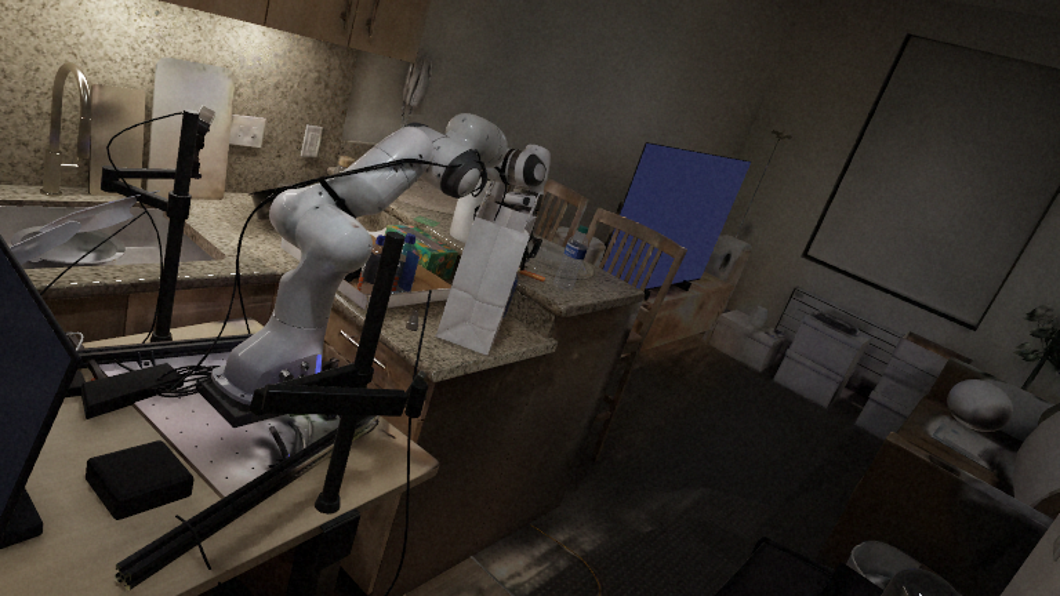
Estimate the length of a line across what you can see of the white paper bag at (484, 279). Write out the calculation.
Real span ≈ 40.2 cm
Edges: (462, 346), (508, 208)
Span in the image = √((508 − 462)² + (346 − 208)²) = 145 px
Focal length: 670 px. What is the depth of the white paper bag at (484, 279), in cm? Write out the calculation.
Distance = focal length × real span / span in the image = 670 × 40.2 / 145 = 185.8 cm
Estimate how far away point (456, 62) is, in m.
2.79
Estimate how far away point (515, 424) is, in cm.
208.1
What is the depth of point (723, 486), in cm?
322.7
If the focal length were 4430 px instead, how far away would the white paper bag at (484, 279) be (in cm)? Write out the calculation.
Distance = focal length × real span / span in the image = 4430 × 40.2 / 145 = 1228.2 cm
